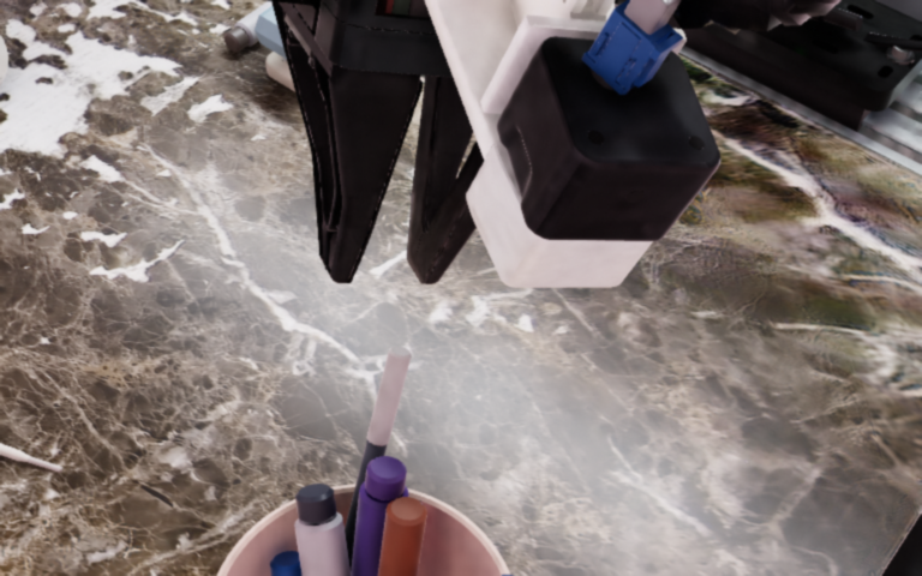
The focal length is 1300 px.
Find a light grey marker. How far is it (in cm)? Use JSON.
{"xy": [328, 535], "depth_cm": 39.6}
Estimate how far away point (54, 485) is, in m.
0.54
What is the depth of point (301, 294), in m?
0.61
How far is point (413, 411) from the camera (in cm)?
56.7
